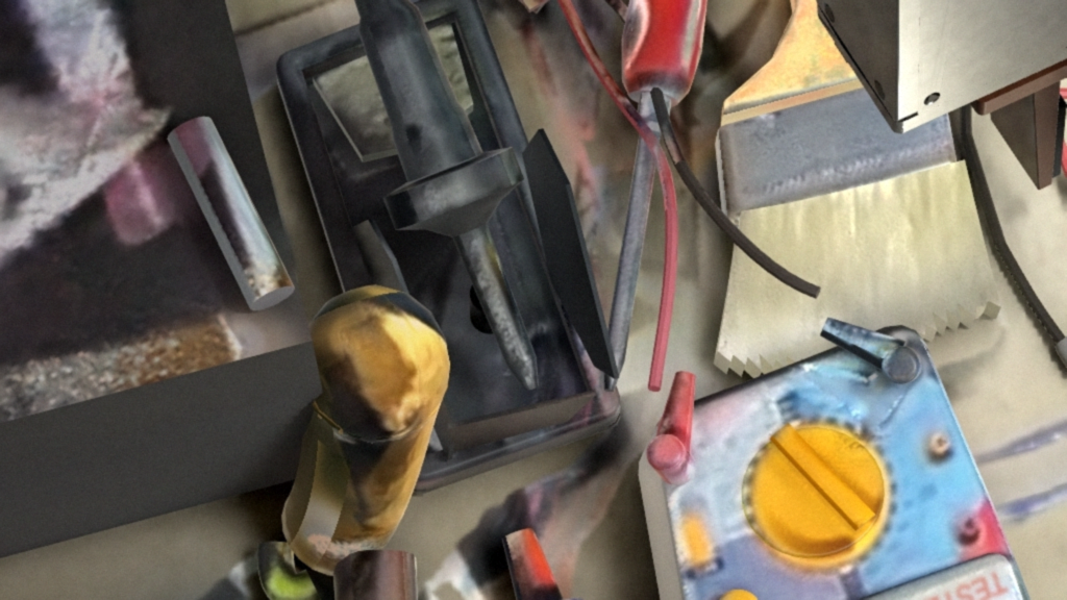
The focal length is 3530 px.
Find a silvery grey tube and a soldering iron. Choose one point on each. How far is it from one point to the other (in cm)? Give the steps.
Silvery grey tube: pixel (201, 165), depth ≈ 93.0 cm
Soldering iron: pixel (440, 168), depth ≈ 102.1 cm
Gap across the image ≈ 6.1 cm
Depth gap = 102.1 - 93.0 = 9.1 cm
Distance = √(gap across the image² + depth gap²) = √(6.1² + 9.1²) = 11.0 cm
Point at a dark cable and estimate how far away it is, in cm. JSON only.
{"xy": [807, 289], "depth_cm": 101.8}
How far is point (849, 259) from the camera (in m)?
1.067
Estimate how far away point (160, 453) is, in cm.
99.3
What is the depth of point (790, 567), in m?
1.011
